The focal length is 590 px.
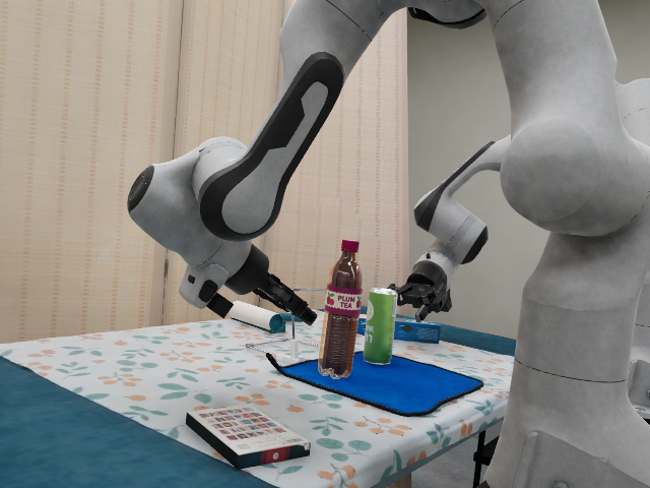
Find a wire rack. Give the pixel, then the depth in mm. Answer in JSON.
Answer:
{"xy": [293, 357], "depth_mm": 1115}

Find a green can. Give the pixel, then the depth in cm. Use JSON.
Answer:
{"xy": [385, 313], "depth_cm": 114.8}

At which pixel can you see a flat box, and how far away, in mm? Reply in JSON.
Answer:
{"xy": [252, 437], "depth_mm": 708}

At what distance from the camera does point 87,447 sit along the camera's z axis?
677mm

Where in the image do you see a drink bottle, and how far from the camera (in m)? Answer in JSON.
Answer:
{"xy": [338, 315], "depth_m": 1.020}

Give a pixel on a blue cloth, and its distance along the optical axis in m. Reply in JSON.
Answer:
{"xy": [408, 390], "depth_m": 1.011}

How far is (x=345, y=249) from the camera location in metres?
1.031

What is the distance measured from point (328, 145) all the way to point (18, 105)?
0.913m

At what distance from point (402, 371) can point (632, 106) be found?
650mm

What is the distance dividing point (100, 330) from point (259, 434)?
855 millimetres

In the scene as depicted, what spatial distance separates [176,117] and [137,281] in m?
0.417

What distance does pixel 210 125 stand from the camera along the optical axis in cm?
162.1

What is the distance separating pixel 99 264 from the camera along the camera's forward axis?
4.671 feet

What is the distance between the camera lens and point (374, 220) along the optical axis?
190.0 cm

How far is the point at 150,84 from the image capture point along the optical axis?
4.743 ft

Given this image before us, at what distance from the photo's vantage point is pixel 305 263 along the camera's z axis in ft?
6.339

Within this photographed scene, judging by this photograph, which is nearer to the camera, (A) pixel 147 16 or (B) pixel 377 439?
(B) pixel 377 439

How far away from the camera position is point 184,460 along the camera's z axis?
26.42 inches

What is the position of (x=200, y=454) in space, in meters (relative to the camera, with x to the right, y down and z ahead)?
(-0.144, 0.245, 0.689)

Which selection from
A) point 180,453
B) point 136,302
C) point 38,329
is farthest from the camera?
point 136,302

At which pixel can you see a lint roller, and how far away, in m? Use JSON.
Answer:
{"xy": [270, 317], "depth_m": 1.356}

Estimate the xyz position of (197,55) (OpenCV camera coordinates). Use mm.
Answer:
(-330, -488, 1536)

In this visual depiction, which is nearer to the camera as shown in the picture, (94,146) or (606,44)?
(606,44)
